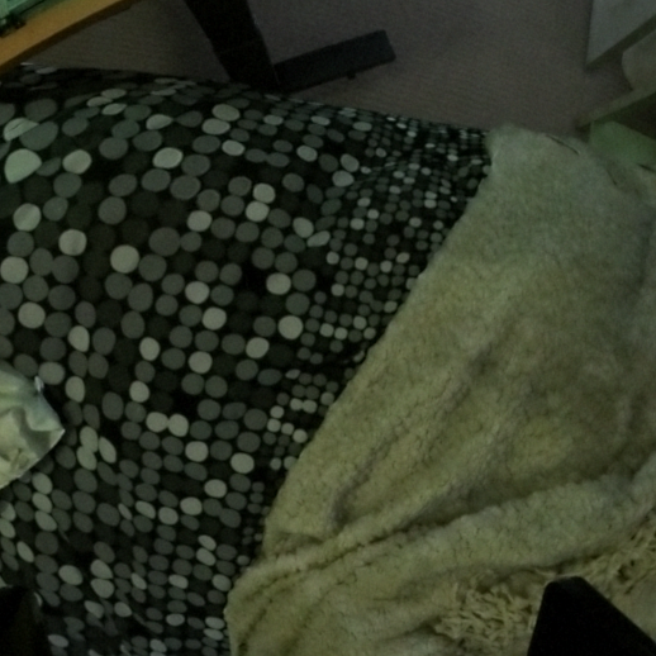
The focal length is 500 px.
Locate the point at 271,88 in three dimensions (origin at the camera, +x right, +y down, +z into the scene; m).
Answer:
(-0.111, -0.500, 0.954)

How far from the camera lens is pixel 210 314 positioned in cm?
46.2

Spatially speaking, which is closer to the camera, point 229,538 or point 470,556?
point 470,556

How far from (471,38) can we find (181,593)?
4.369ft

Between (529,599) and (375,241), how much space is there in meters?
0.392

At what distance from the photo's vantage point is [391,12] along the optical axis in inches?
43.26

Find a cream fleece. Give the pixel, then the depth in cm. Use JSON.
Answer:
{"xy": [488, 409], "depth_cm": 43.7}

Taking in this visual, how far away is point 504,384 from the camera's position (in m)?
0.437

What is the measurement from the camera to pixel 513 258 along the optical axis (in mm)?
457

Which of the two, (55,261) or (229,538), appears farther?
(229,538)

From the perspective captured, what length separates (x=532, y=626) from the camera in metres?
0.409

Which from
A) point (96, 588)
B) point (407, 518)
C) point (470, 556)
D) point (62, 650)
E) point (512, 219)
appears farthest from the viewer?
point (62, 650)

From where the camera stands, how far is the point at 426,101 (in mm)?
1141

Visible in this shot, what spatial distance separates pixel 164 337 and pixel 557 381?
1.243 ft

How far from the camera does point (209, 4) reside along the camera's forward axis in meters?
0.533

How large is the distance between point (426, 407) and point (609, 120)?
100.1 cm

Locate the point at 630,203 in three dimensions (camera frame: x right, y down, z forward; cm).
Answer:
(34.7, -12.8, 48.5)

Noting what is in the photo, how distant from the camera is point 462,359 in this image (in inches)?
17.07
